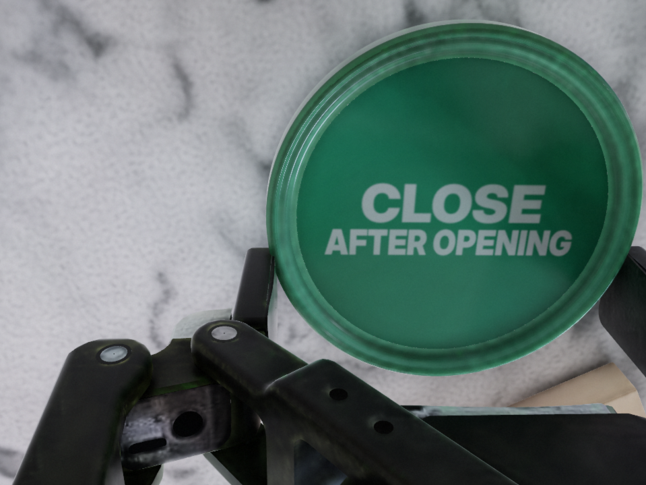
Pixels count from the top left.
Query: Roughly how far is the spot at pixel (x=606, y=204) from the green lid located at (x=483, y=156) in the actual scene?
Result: 0.032 m.
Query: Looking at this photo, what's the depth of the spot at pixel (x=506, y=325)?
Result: 0.161 m.
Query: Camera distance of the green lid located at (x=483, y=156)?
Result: 0.142 m.
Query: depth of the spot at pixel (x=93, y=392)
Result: 0.096 m.
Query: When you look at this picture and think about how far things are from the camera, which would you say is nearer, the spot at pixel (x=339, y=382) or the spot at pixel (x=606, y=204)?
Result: The spot at pixel (x=339, y=382).
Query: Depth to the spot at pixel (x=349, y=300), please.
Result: 0.156 m.
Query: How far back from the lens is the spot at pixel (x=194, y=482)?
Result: 0.215 m.
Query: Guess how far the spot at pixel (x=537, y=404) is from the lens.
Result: 0.202 m.
